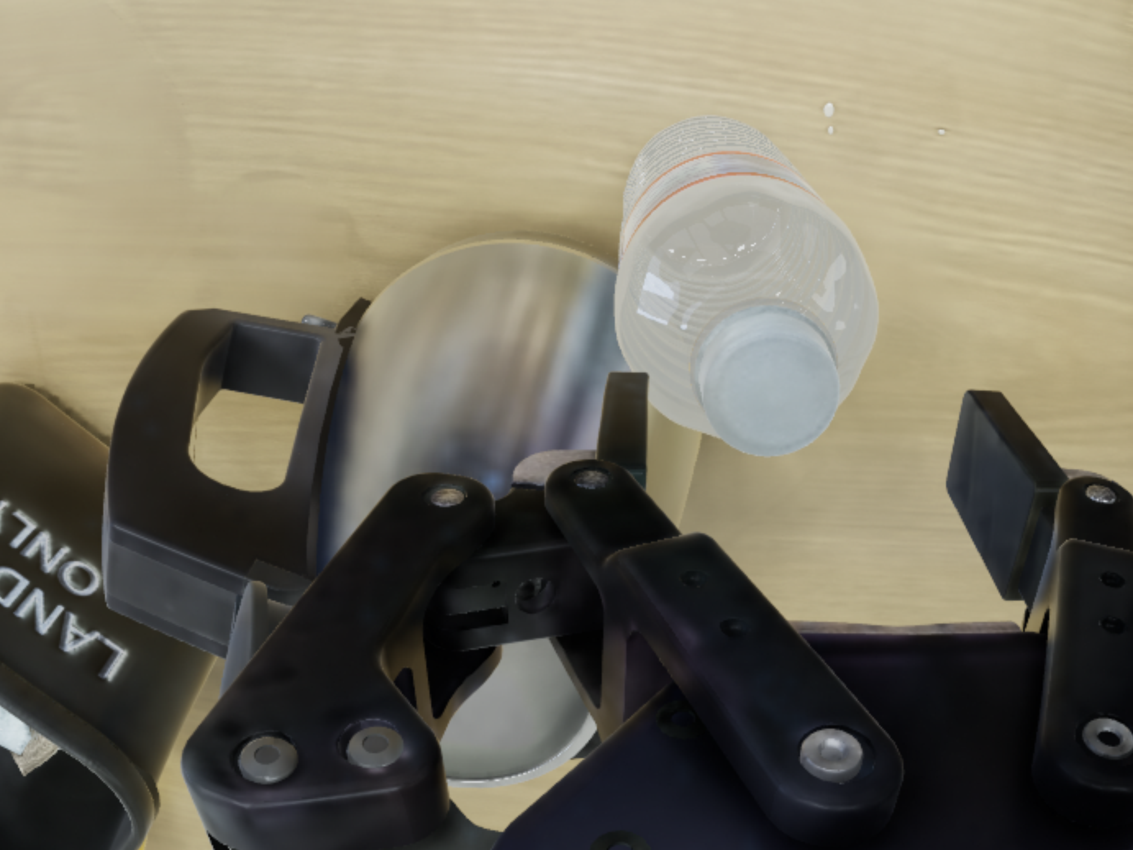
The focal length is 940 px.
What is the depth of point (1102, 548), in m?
0.10
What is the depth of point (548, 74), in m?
0.33
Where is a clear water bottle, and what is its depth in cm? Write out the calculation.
Pixel: (694, 235)
Endpoints: (614, 302), (854, 236)
Size in pixels = √((854 − 614)² + (302 − 236)²) = 249 px
Real size ≈ 5.6 cm
Depth = focal length × real size ÷ size in pixels = 940 × 5.6 ÷ 249 = 21.1 cm
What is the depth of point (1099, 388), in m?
0.39
